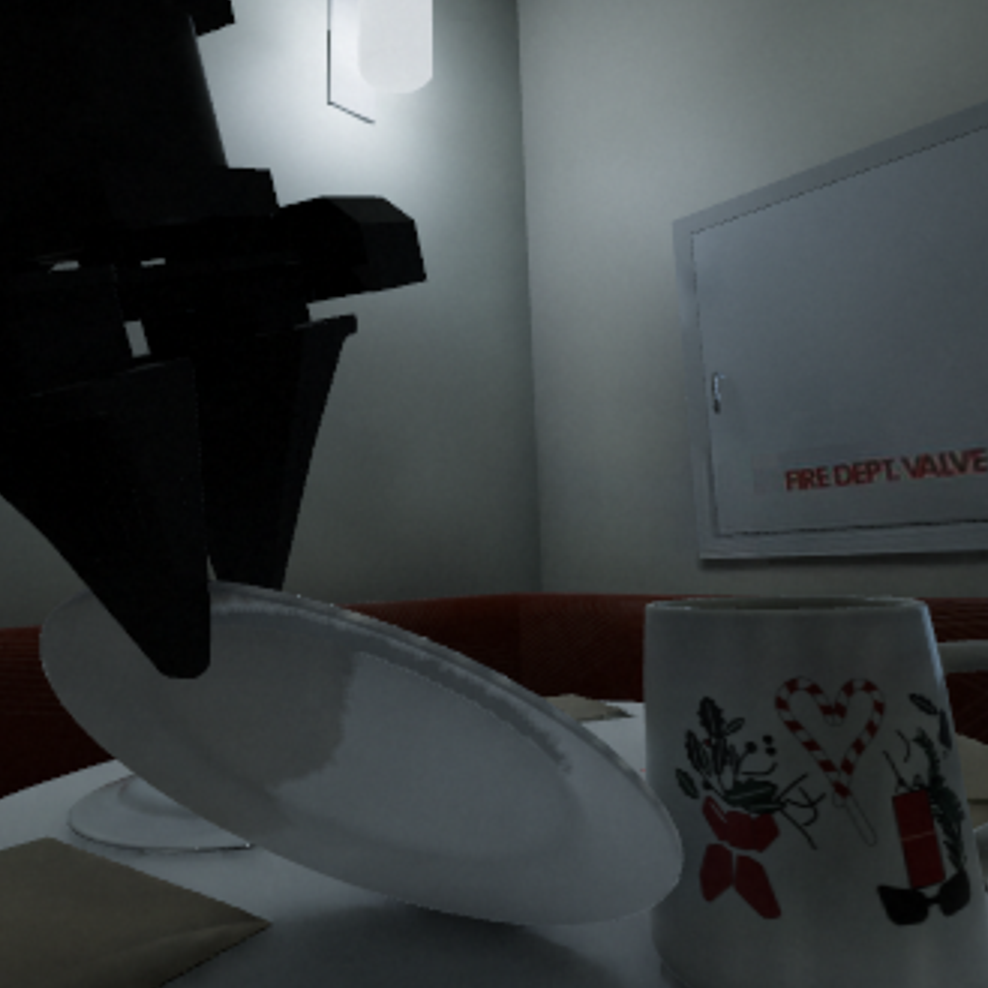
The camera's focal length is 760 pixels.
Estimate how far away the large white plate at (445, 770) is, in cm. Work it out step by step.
True size ≈ 17.7 cm
Opposite edges: (44, 624), (678, 878)
Size in the image = √((678 − 44)² + (878 − 624)²) = 683 px
Distance = focal length × true size / size in the image = 760 × 17.7 / 683 = 19.7 cm
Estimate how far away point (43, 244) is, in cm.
13.4
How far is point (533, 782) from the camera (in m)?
0.203
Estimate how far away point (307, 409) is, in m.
0.182
